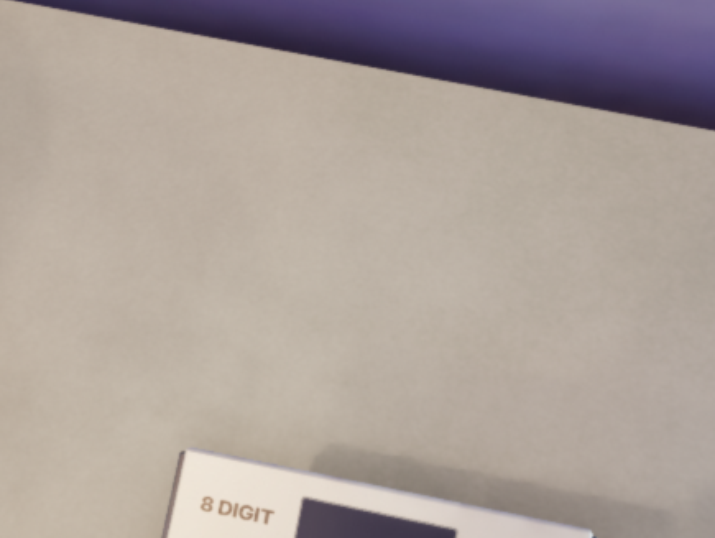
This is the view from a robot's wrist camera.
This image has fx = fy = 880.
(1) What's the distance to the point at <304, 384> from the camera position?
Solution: Roughly 0.273 metres
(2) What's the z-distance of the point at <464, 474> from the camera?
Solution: Roughly 0.257 metres
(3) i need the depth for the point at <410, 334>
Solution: Roughly 0.276 metres
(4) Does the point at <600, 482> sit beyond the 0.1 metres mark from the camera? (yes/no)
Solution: Yes
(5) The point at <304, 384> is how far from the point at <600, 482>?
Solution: Roughly 0.092 metres
